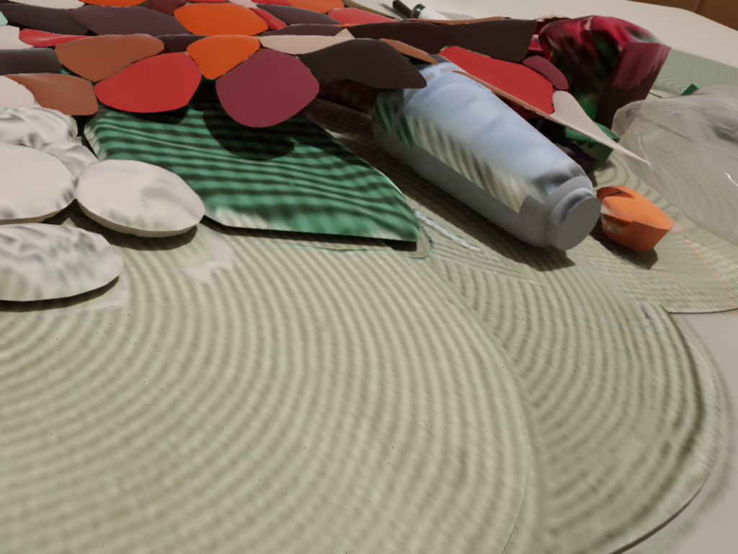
- real distance the white fabric disc at (x=122, y=205) to the light blue cylinder at (x=511, y=181): 0.17 m.
- distance camera to pixel (x=710, y=452): 0.33 m.
- range to pixel (x=201, y=407): 0.27 m.
